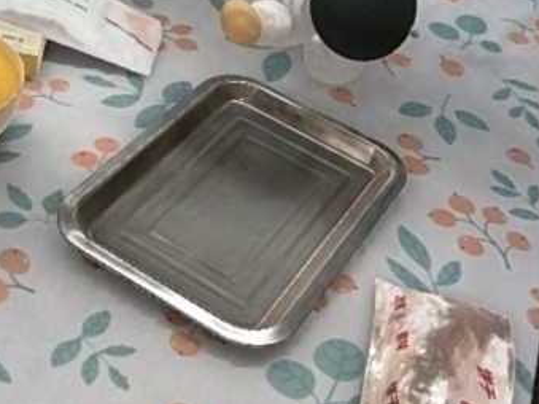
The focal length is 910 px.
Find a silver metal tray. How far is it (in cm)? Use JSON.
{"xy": [224, 178], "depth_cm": 70.6}
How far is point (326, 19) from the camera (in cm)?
60.1
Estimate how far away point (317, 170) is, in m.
0.73
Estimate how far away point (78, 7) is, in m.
0.77
